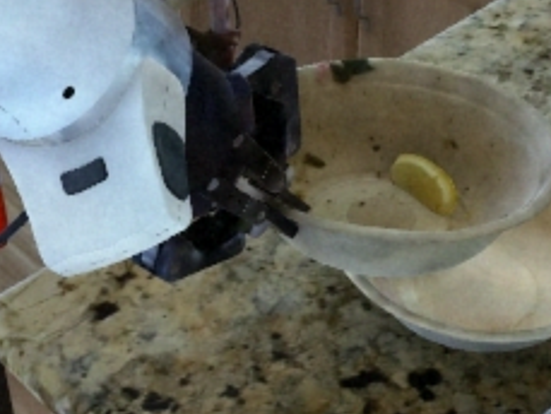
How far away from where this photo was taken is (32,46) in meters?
0.46

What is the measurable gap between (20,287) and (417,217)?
302mm

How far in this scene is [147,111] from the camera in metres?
0.51

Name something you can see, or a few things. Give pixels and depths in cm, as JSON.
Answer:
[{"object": "yellow lemon slice", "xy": [403, 176], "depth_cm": 81.6}]

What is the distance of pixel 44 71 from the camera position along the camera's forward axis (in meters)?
0.48

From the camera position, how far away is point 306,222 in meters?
0.68

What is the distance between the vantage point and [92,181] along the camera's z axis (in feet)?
1.67

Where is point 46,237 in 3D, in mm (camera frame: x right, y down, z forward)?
(-94, 12, 519)

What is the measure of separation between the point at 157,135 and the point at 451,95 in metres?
0.36

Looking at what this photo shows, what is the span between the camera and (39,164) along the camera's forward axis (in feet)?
1.71

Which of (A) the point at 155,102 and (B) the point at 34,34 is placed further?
(A) the point at 155,102

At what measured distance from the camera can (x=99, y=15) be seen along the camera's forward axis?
49.1 cm

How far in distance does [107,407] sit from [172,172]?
1.151ft

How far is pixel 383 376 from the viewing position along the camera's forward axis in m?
0.84

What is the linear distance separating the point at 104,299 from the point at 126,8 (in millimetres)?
428

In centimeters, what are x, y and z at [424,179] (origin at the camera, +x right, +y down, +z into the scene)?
(9.3, -1.7, 80.4)
